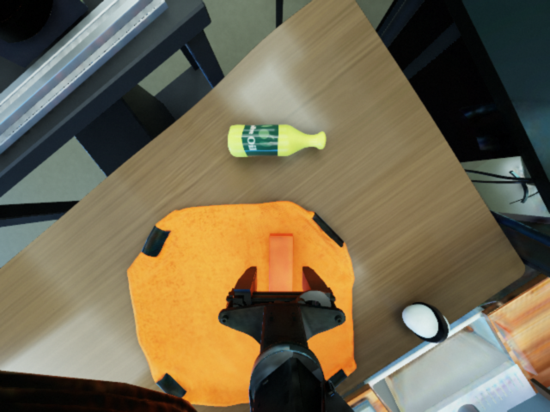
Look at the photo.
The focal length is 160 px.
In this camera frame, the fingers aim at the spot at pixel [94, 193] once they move up.
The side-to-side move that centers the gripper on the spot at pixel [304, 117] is 3.0 centimetres to the right.
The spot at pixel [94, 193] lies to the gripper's left.
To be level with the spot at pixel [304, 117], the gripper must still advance 1.9 centimetres.
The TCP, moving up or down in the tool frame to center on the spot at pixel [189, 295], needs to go 3.8 centimetres down.
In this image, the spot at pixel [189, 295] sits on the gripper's left.
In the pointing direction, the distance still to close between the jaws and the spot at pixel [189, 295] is 1.9 centimetres.
